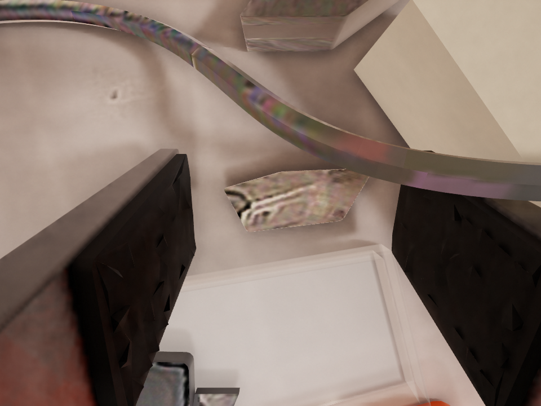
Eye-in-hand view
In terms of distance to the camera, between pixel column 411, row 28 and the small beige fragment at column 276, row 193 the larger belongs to the small beige fragment at column 276, row 193.
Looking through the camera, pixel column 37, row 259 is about 3.5 centimetres away.
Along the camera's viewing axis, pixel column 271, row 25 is 7.9 centimetres out.
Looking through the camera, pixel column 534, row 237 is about 4.1 centimetres away.
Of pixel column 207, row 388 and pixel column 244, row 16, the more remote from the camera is pixel column 207, row 388.
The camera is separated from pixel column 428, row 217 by 6.4 centimetres.
